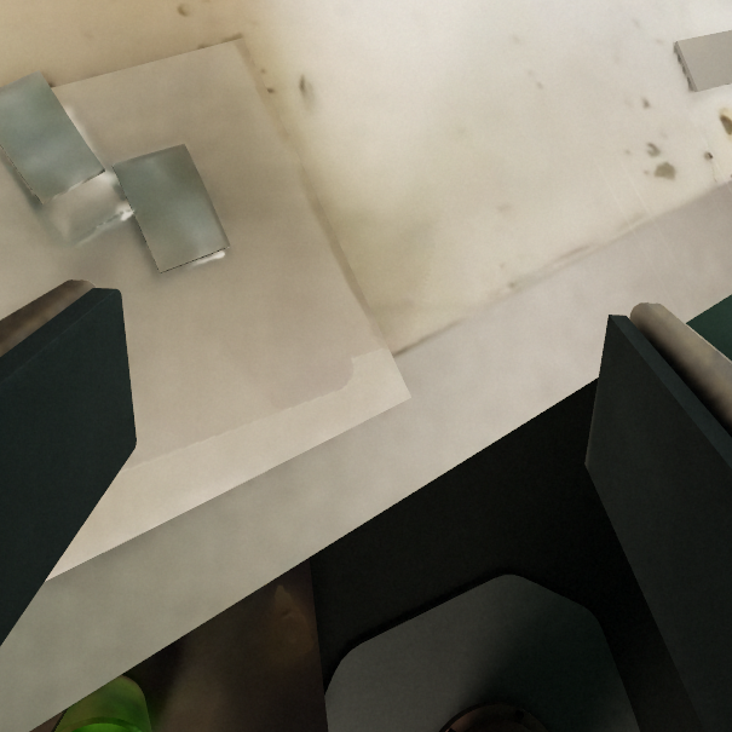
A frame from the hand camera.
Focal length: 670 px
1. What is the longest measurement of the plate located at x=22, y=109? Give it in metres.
0.03
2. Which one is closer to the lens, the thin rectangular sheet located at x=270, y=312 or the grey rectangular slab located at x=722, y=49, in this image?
thin rectangular sheet
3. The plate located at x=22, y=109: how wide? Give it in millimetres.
19
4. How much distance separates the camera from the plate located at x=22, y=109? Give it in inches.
7
